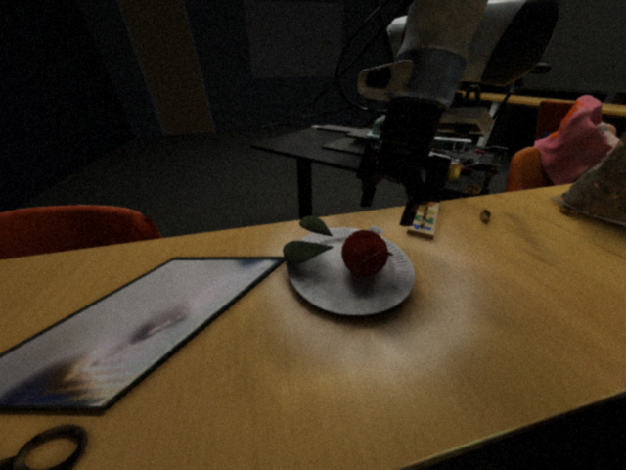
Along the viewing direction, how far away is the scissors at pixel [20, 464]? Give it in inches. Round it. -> The estimated depth of the scissors at pixel [20, 464] from the camera is 8 inches.
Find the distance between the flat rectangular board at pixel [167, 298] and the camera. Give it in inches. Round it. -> The range from the camera to the flat rectangular board at pixel [167, 298] is 15 inches.
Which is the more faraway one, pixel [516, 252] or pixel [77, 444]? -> In this photo, of pixel [516, 252] and pixel [77, 444], the more distant one is pixel [516, 252].
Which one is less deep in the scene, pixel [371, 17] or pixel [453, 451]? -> Measured from the camera, the closer of pixel [371, 17] and pixel [453, 451] is pixel [453, 451].
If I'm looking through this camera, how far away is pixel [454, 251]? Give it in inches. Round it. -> From the lens, pixel [454, 251] is about 19 inches away.
